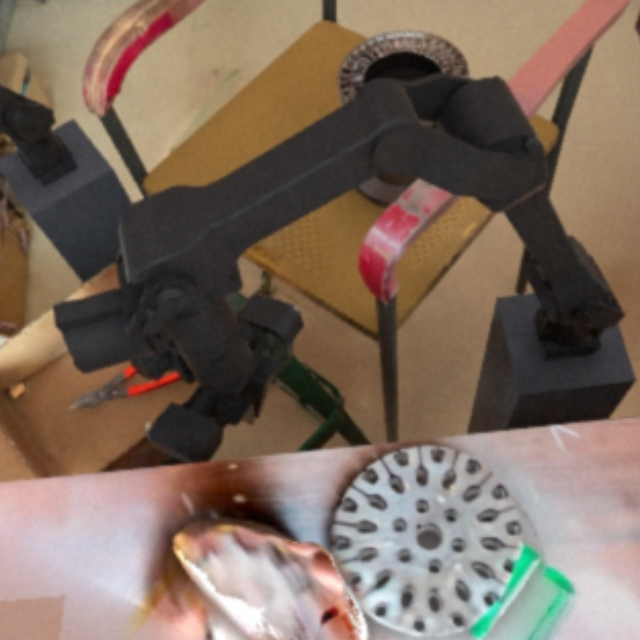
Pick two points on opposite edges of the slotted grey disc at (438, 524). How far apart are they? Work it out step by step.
Actual size ≈ 12.2 cm
Opposite edges: (358, 605), (492, 472)
Size in pixels = √((492 - 358)² + (605 - 472)²) = 189 px
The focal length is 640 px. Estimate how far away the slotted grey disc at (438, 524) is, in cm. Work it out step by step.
Distance from the camera = focal length × actual size / size in pixels = 640 × 12.2 / 189 = 41.3 cm
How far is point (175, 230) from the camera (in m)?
0.44
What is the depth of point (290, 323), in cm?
63.0
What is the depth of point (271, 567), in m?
0.39
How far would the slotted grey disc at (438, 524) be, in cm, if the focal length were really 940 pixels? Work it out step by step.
Distance from the camera = focal length × actual size / size in pixels = 940 × 12.2 / 189 = 60.7 cm
